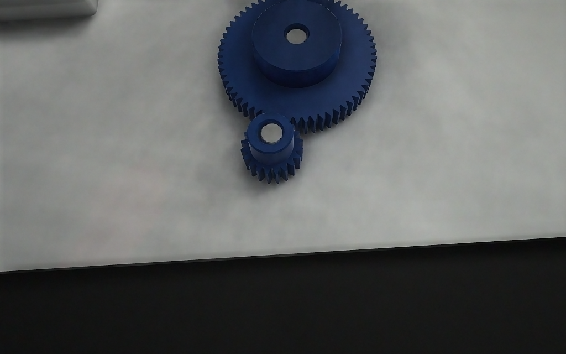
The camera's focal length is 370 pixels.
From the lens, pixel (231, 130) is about 14.6cm away.
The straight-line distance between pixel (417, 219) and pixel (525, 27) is 10.1cm.
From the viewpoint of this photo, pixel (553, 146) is 13.9cm away.
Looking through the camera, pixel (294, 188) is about 13.7cm away.
